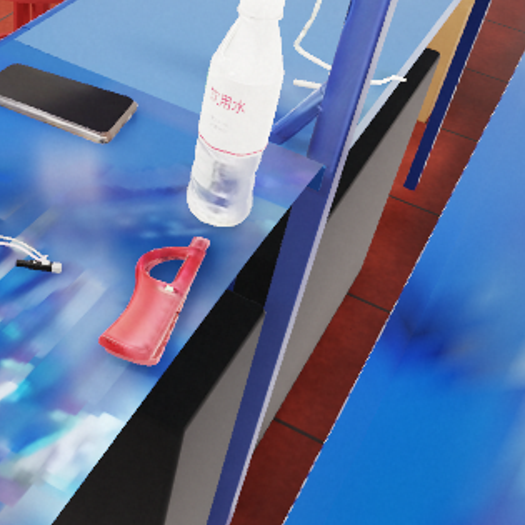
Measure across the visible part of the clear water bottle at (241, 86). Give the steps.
Actual span ≈ 6.1 cm
Endpoints: (206, 79), (279, 94)
Span in pixels = √((279 - 206)² + (94 - 79)²) = 75 px
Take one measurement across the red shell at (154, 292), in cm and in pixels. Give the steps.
Actual span ≈ 4.1 cm
Endpoints: (135, 283), (179, 305)
Span in pixels = √((179 - 135)² + (305 - 283)²) = 49 px
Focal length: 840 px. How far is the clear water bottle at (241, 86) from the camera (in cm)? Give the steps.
Distance = focal length · actual span / span in pixels = 840 · 6.1 / 75 = 68.3 cm
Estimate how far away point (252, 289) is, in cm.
107.9
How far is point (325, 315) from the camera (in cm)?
160.6
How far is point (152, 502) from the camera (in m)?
0.94
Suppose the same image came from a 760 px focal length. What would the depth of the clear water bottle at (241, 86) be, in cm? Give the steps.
Distance = focal length · actual span / span in pixels = 760 · 6.1 / 75 = 61.8 cm
